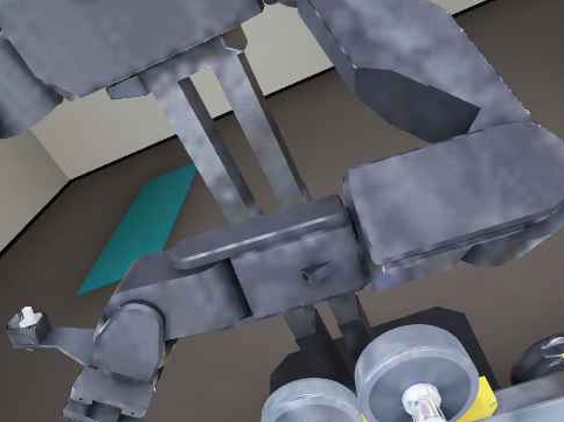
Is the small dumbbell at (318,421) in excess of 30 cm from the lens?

Yes

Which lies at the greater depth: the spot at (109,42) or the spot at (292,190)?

The spot at (292,190)

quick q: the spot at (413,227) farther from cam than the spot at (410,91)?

No

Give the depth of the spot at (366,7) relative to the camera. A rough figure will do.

42 cm

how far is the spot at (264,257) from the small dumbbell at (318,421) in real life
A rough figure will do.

20 cm

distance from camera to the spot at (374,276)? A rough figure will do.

34 cm

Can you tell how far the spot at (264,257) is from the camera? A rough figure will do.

36 cm

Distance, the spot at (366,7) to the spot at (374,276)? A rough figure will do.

25 cm

